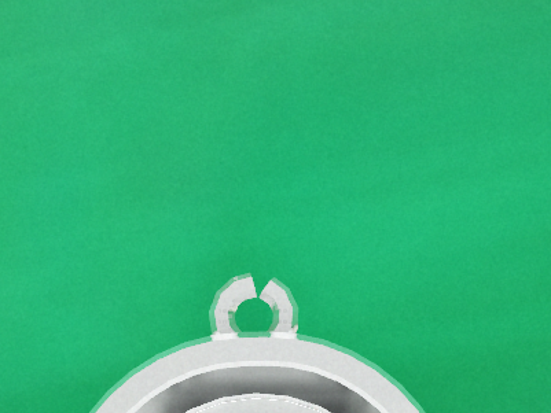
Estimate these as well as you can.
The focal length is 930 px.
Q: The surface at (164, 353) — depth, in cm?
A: 8.3 centimeters
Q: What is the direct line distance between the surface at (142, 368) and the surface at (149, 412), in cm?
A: 0.4 centimeters
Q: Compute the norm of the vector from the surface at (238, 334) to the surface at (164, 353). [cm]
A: 0.7 centimeters
